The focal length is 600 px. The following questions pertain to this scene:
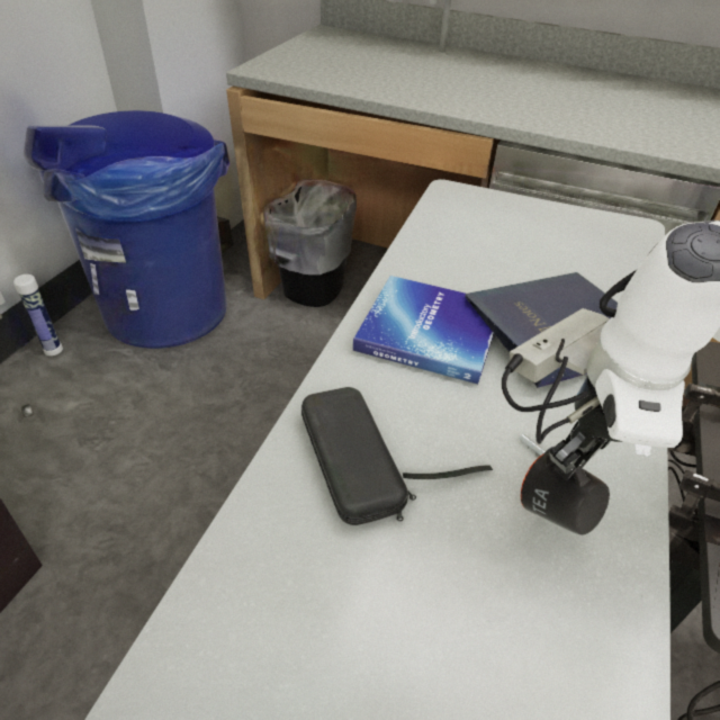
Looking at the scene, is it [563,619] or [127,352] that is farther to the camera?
[127,352]

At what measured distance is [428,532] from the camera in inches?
32.95

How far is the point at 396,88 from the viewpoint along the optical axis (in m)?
1.792

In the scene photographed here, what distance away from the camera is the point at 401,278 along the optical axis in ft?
4.028

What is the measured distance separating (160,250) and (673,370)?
168.1cm

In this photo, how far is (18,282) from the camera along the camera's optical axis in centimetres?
193.2

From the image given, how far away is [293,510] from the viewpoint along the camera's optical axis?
2.811 ft

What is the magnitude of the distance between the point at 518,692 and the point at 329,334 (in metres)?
1.677

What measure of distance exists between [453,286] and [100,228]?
117.6 cm

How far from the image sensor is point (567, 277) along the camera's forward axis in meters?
1.258

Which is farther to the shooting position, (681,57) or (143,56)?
(143,56)

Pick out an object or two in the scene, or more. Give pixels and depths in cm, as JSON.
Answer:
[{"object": "small bin", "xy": [297, 216], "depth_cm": 235.1}, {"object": "blue bin", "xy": [104, 197], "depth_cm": 173.0}, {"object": "black zippered case", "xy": [353, 441], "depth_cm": 89.4}]

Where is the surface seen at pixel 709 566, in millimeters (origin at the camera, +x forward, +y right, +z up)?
(788, 456, -269)

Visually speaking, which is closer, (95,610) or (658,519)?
(658,519)

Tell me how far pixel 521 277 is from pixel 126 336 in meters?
1.469

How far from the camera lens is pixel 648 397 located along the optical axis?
58.3cm

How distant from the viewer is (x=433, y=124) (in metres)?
1.680

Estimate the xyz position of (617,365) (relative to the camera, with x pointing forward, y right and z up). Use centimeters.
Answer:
(58.7, 25.0, -0.5)
